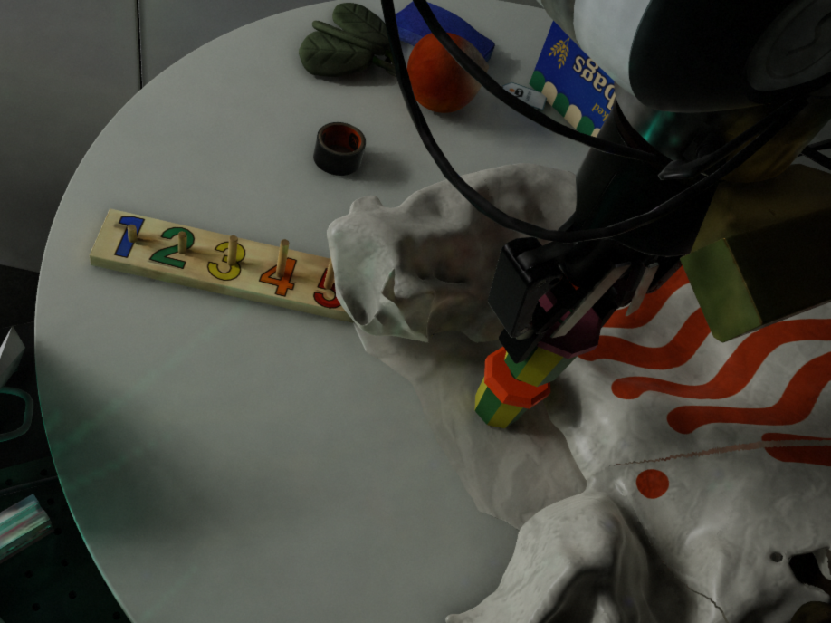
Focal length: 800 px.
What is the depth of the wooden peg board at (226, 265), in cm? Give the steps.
Actual span ≈ 4.9 cm
Edges: (220, 293), (233, 235)
Span in pixels = √((233 − 220)² + (293 − 235)²) = 59 px
Depth = focal length × actual span / span in pixels = 800 × 4.9 / 59 = 66.4 cm
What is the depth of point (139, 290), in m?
0.638
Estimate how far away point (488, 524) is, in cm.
58.3
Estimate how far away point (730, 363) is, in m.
0.646
